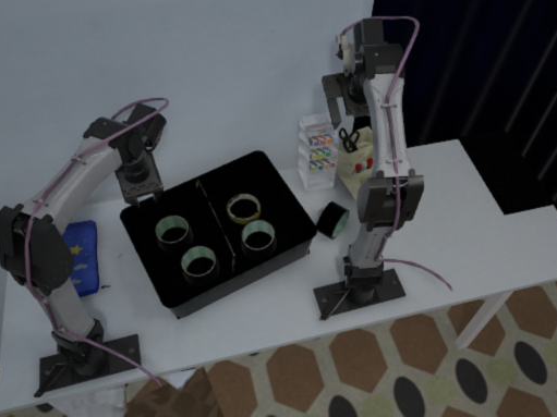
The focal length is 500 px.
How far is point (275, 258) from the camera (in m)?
1.168
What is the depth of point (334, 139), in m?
1.226
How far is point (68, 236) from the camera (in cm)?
125.8
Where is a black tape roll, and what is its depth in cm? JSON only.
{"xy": [179, 220], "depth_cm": 126.4}
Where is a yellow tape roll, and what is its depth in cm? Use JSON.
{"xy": [249, 197], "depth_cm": 133.7}
